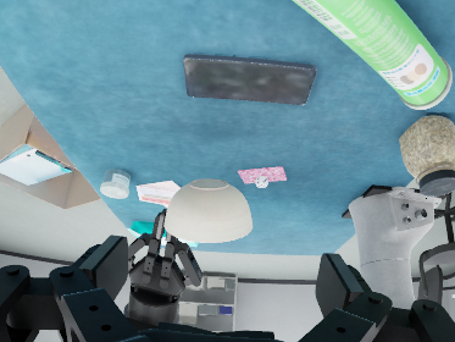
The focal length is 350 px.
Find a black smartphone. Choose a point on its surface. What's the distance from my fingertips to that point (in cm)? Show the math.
Where the fingertips would meet: pixel (223, 261), depth ~ 15.2 cm
Black smartphone: pixel (200, 76), depth ~ 40.5 cm
Ahead = object depth - fingertip depth = 40.5 - 15.2 = 25.3 cm
Right of the fingertips ~ -2.3 cm
Down from the fingertips ~ -15.7 cm
Total distance = sqrt(ahead**2 + right**2 + down**2) = sqrt(25.3**2 + (-2.3)**2 + (-15.7)**2) = 29.9 cm
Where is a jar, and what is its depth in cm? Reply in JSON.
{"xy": [417, 142], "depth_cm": 43.8}
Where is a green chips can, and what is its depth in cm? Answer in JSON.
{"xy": [379, 20], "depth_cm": 24.5}
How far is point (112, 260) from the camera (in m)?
0.127
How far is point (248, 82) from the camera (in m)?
0.409
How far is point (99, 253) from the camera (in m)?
0.123
